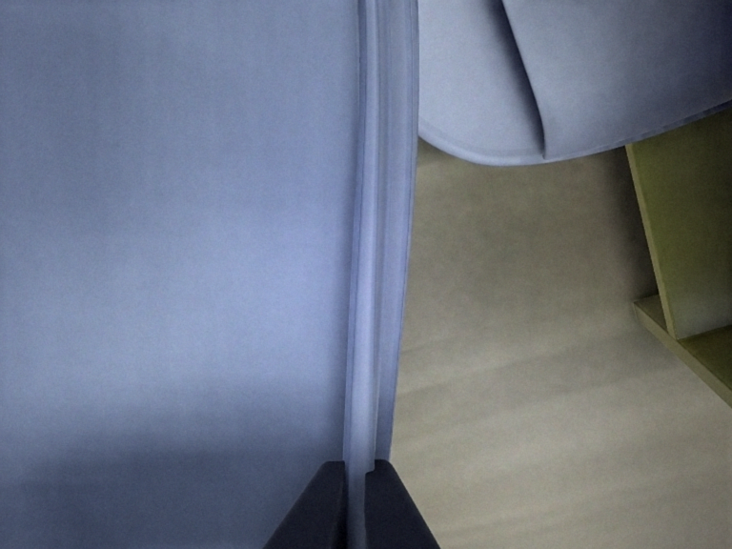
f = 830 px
Find the distance between pixel (715, 192) and the camera.
A) 31.2cm
B) 138.9cm
C) 65.8cm
D) 14.8cm
A)
Find the distance between pixel (649, 285) and the camera.
A) 38.0cm
B) 69.4cm
A)
Find the distance between pixel (502, 172) and the camera.
A) 59.0cm
B) 94.3cm
C) 36.9cm
C)
Find the distance between pixel (254, 178) and the camera.
A) 11.1cm
B) 4.3cm
C) 6.9cm
A)
Find the distance between pixel (308, 59) and the camera.
A) 47.8cm
B) 22.6cm
C) 10.7cm
D) 101.0cm
C)
